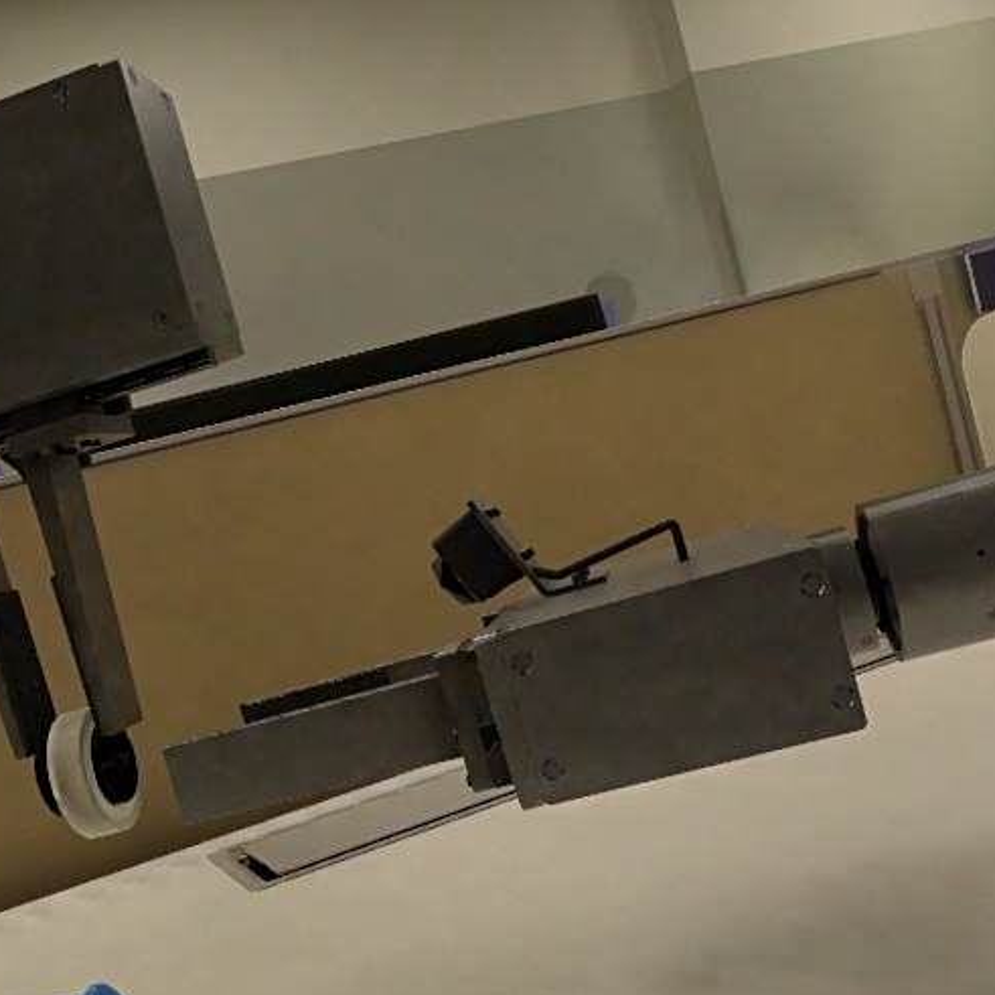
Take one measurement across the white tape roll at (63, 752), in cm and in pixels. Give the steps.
True size ≈ 4.0 cm
Opposite edges: (78, 709), (109, 834)
Size in the image = sqrt((109 - 78)^2 + (834 - 709)^2) = 129 px
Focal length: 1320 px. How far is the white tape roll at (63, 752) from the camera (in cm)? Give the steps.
Depth = focal length * true size / size in the image = 1320 * 4.0 / 129 = 40.9 cm
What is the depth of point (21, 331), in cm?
38.6
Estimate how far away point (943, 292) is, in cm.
110.3
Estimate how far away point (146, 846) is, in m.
0.897
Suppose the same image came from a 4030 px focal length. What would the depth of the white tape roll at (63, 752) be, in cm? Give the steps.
Depth = focal length * true size / size in the image = 4030 * 4.0 / 129 = 125.0 cm
